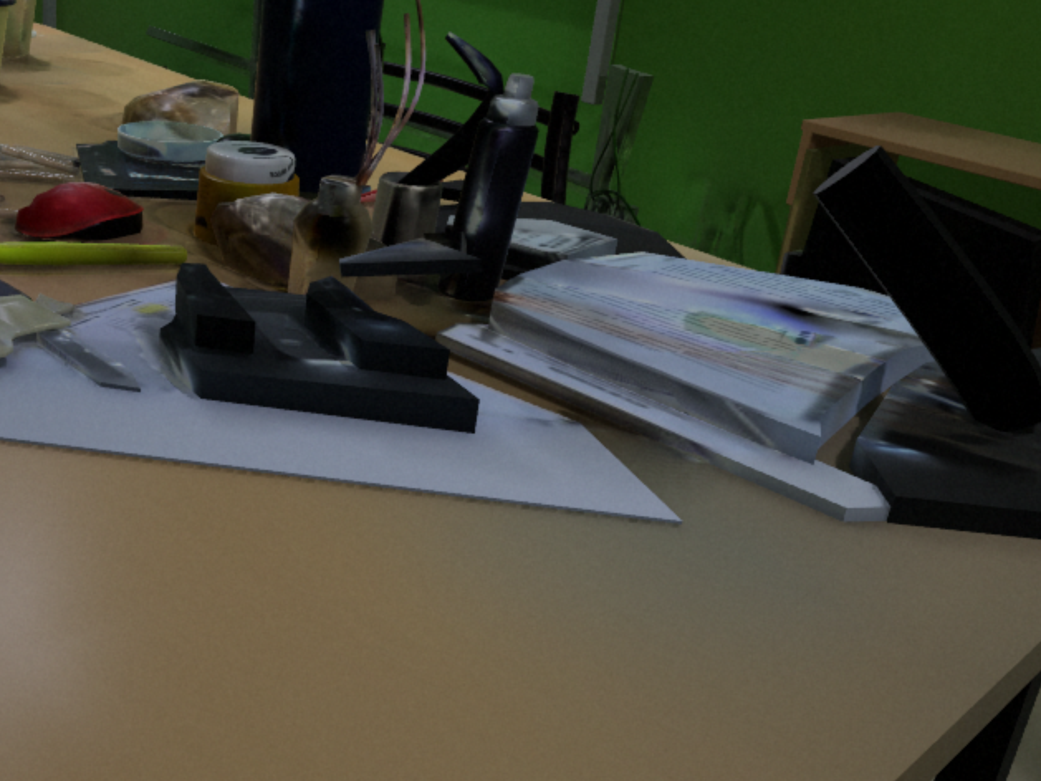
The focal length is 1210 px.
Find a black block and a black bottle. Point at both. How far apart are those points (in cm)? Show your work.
Black block: pixel (211, 335), depth ≈ 66.5 cm
Black bottle: pixel (494, 174), depth ≈ 84.3 cm
Difference across the image ≈ 19.9 cm
Depth difference = 84.3 - 66.5 = 17.8 cm
Straight-line distance = √(difference across the image² + depth difference²) = √(19.9² + 17.8²) = 26.7 cm
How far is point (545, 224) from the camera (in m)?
0.996
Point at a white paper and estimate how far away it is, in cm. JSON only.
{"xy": [573, 459], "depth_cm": 64.7}
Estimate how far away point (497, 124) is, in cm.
83.5
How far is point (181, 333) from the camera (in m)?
0.688
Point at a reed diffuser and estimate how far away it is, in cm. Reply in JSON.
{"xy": [340, 230], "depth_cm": 80.9}
